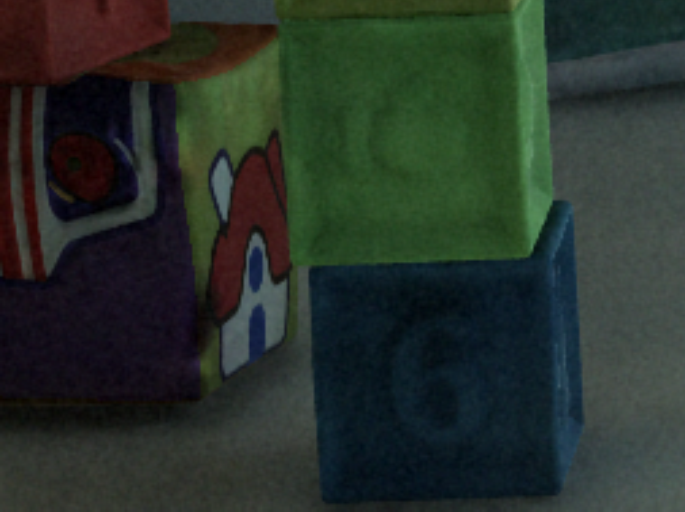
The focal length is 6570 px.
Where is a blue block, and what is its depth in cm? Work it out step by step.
Location: (496, 418)
Edge pixels: (441, 260), (453, 498)
Size in pixels = √((453 - 441)² + (498 - 260)²) = 238 px
Physical size ≈ 5.4 cm
Depth = focal length × physical size / size in pixels = 6570 × 5.4 / 238 = 149.1 cm
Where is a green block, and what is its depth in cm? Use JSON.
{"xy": [372, 144], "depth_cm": 145.6}
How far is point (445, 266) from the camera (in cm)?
145.7
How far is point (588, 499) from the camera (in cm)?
146.1
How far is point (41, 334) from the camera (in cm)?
154.6
